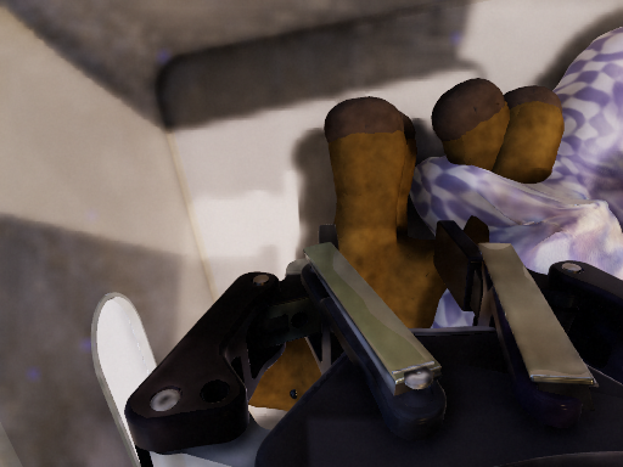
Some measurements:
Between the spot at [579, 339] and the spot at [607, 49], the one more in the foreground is the spot at [579, 339].
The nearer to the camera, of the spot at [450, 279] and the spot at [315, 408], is the spot at [315, 408].
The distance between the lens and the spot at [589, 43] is 23.0 cm.
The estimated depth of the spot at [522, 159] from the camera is 17.5 cm.
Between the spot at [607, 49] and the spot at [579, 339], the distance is 17.2 cm.
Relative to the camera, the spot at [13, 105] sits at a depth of 9.2 cm.
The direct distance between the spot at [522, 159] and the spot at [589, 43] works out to 11.8 cm.
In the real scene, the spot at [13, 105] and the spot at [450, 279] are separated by 14.5 cm, point to point.
